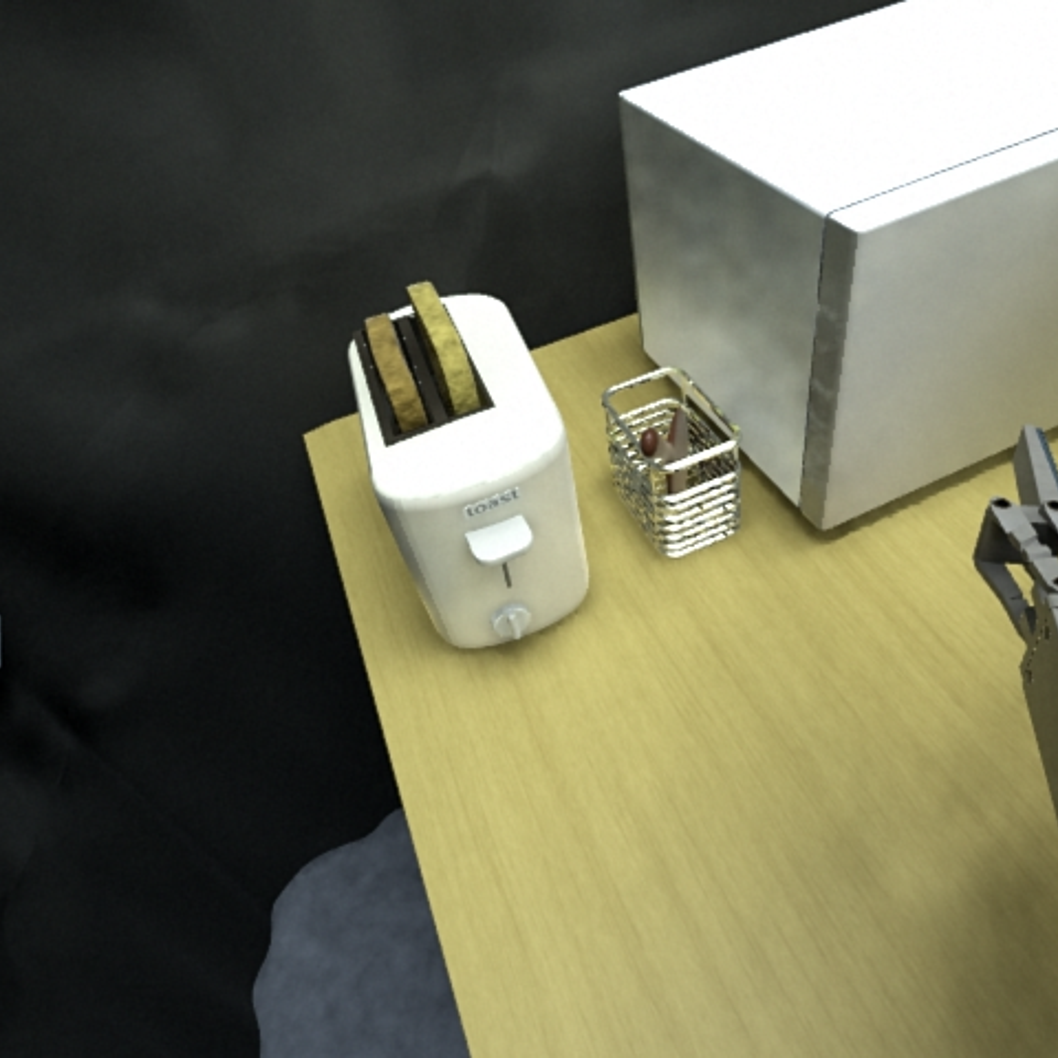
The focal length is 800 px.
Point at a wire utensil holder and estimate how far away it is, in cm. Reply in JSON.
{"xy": [624, 466], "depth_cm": 61.7}
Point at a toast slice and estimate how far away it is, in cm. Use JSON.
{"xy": [459, 386], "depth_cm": 50.8}
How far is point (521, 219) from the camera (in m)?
0.753
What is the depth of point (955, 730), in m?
0.488
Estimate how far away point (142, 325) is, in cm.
66.8
